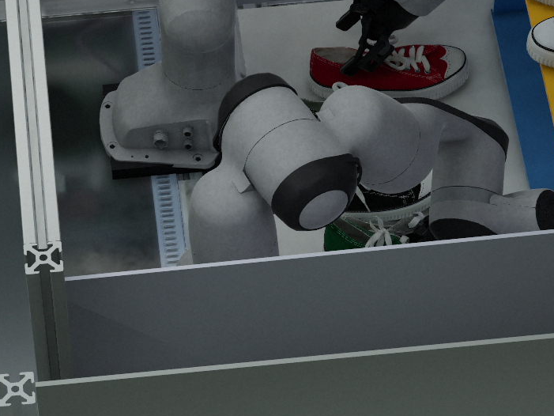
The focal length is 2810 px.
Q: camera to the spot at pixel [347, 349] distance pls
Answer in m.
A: Around 3.21 m
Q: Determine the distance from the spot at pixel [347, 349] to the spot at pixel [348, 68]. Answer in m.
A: Around 1.15 m
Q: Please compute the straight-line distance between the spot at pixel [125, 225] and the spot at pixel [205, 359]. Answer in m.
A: Around 1.05 m
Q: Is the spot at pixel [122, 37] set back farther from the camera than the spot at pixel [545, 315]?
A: Yes
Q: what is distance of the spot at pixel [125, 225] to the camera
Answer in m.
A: Around 4.22 m
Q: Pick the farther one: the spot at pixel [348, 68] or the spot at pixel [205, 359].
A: The spot at pixel [348, 68]
